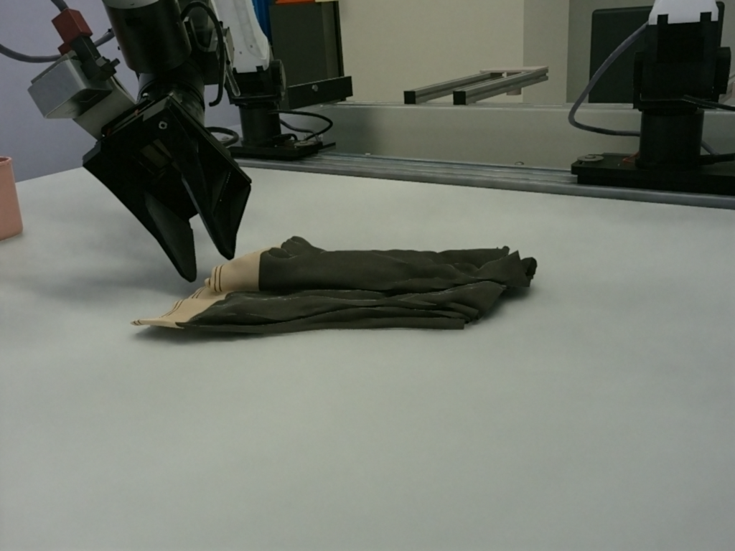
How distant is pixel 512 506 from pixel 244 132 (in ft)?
2.915

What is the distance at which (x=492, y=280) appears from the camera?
483 mm

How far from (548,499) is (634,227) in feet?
1.320

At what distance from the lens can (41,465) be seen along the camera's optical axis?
0.345m

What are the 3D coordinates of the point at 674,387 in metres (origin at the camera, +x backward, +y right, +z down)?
(-0.372, 0.165, 0.060)

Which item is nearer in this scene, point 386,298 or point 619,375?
point 619,375

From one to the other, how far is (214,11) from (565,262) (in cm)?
41.3

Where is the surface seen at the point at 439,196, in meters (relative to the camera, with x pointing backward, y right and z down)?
(-0.783, 0.082, -0.089)

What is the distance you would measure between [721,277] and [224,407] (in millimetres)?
370

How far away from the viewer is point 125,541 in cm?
28.9

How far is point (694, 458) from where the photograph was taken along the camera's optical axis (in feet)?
1.030

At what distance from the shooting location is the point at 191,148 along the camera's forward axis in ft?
1.700

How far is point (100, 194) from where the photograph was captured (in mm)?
921

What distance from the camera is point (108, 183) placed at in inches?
21.05

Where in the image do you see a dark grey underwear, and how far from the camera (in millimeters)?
[291, 290], 521 millimeters

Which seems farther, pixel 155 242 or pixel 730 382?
pixel 155 242

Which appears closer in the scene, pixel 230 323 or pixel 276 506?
pixel 276 506

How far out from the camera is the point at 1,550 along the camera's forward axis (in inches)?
11.39
